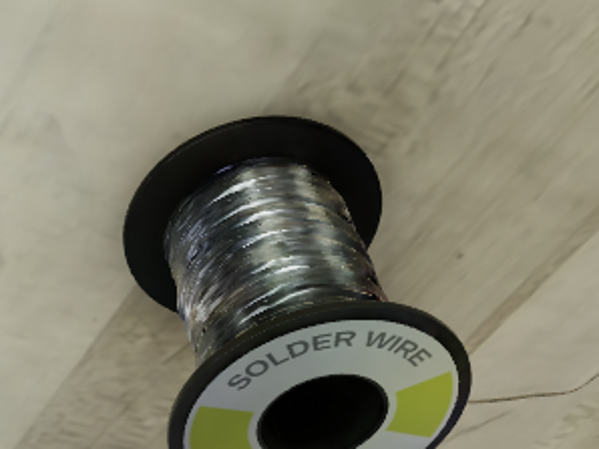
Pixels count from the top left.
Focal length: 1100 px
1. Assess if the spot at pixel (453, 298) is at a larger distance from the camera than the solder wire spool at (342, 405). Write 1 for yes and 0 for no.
1
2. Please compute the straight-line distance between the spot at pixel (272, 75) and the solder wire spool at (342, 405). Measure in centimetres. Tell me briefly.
About 6.4 centimetres.
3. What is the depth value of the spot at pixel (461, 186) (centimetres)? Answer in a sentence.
The camera is 24.3 centimetres from the spot at pixel (461, 186).
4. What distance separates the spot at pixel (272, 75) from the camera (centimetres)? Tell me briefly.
About 21.1 centimetres.
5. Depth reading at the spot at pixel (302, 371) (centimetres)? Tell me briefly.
About 18.4 centimetres from the camera.
